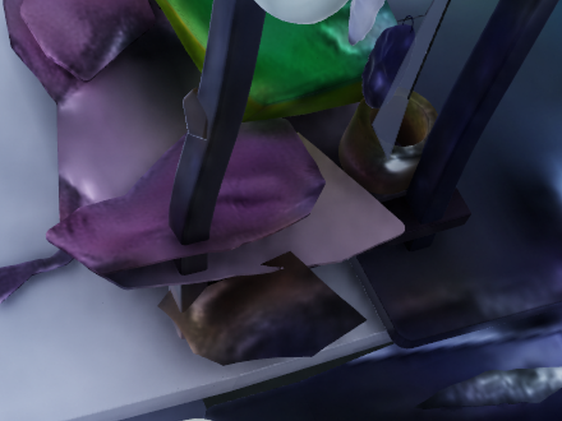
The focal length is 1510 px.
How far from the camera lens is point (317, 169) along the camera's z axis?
39.77 inches

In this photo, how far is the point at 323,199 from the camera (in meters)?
1.039

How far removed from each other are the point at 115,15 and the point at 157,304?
0.205 metres

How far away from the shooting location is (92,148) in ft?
3.330

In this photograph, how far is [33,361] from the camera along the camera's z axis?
3.286ft

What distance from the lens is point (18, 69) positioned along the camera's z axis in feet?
3.693

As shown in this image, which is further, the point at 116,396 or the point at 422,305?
the point at 422,305

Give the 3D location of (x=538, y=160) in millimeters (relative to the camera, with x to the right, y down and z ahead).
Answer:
(197, -39, 1178)

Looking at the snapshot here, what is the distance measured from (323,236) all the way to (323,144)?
0.283 ft

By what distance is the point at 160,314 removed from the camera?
1.044 m

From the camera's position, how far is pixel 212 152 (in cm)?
86.7

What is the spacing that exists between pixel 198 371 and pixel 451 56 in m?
0.355

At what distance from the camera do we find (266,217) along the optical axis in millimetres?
976

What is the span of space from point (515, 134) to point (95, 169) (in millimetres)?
356

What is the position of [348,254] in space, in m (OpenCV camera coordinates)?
(0.044, 0.029, 1.016)
